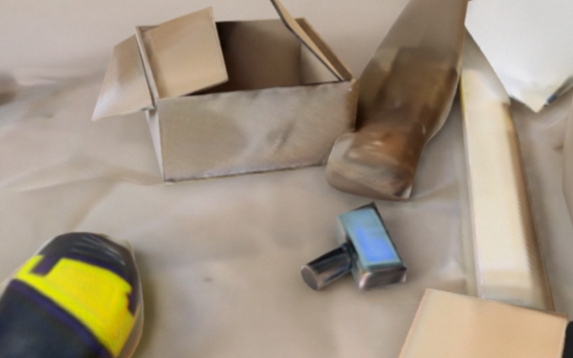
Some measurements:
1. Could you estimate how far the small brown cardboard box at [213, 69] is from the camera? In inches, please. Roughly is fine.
12 inches
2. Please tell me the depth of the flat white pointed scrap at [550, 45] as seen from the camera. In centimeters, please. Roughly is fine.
41 centimeters
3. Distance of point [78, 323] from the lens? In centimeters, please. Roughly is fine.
24 centimeters
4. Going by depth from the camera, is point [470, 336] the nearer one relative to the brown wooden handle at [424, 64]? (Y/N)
Y
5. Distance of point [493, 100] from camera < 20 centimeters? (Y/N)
N
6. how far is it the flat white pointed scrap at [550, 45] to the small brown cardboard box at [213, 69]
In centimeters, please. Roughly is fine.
19 centimeters
